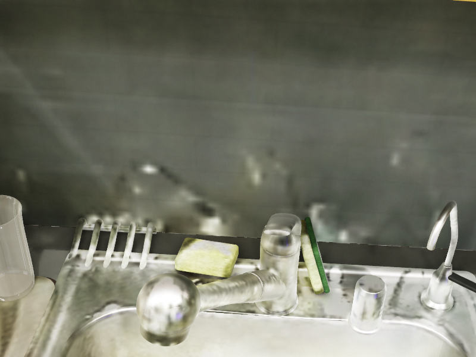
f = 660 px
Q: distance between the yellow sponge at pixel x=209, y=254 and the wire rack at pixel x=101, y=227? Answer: Just about 170 millimetres.
